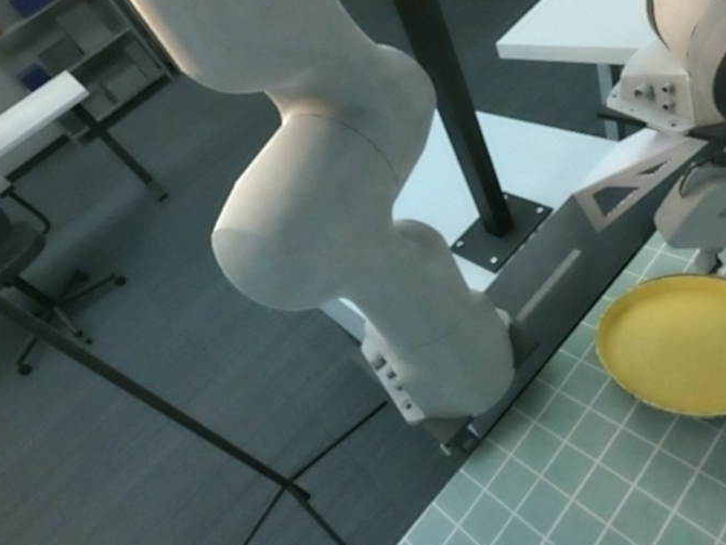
* **nearer of the spot at [725, 99] and the spot at [212, 449]:** spot at [725, 99]
* **nearer of the spot at [666, 150] and the spot at [250, 354]:** spot at [666, 150]
* **nearer of the spot at [441, 207] and the spot at [258, 267]:** spot at [258, 267]
* **measured depth of the spot at [212, 505] (m):** 1.659
